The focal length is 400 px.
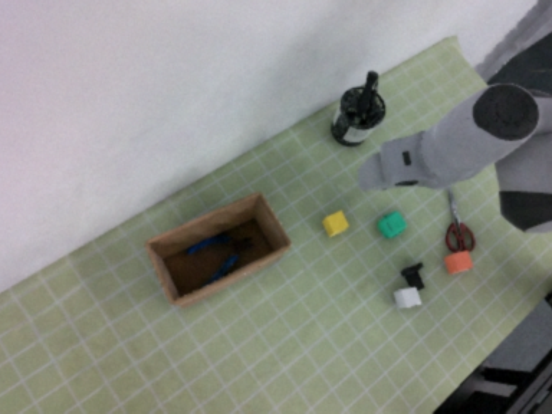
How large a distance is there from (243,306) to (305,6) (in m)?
0.49

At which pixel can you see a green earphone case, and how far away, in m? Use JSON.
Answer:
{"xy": [387, 223], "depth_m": 0.782}

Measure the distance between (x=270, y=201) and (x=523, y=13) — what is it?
1.17 meters

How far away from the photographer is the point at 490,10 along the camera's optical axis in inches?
40.13

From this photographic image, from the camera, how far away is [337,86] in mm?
810

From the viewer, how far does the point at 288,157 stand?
82.1 centimetres

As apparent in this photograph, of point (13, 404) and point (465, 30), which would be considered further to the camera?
point (465, 30)

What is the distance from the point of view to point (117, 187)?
0.61 metres

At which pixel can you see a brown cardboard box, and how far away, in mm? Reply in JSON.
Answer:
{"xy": [178, 288], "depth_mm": 711}

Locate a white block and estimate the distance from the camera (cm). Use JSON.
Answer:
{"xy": [410, 295], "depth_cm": 73.1}

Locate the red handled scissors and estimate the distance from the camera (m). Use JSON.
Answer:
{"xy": [453, 206], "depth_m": 0.829}

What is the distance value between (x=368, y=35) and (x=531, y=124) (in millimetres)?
355

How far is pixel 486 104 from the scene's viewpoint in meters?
0.43

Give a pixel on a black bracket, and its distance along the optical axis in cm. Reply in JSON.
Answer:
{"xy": [411, 270], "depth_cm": 76.4}

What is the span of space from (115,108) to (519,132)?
0.44 m

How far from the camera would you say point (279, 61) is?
0.58m

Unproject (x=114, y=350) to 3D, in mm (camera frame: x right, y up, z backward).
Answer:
(-261, -232, -675)

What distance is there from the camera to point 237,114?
64.6 centimetres

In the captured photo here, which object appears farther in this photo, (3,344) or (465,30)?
(465,30)

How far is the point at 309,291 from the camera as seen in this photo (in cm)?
74.3

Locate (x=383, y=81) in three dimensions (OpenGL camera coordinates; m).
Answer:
(0.246, 0.289, -0.909)
